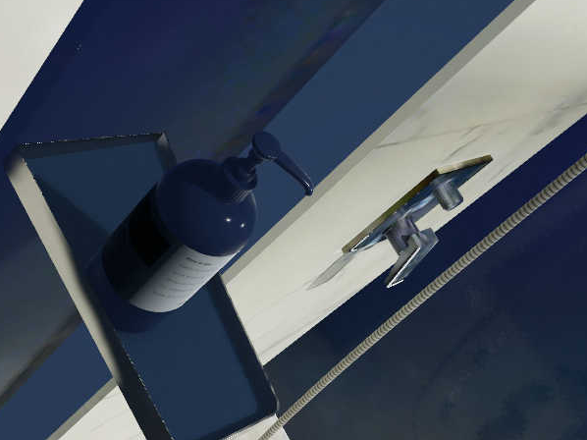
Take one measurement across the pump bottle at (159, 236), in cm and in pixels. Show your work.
Real size: about 7.0 cm
Endpoints: (132, 209), (205, 282)
Size in the image = sqrt((205 - 132)^2 + (282 - 209)^2) = 103 px
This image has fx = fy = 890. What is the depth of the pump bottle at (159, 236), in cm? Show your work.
Depth = focal length * real size / size in the image = 890 * 7.0 / 103 = 60.5 cm
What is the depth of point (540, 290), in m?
1.625
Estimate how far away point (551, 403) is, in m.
1.658
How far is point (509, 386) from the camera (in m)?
1.706
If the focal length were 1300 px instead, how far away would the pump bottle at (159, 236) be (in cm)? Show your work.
Depth = focal length * real size / size in the image = 1300 * 7.0 / 103 = 88.3 cm
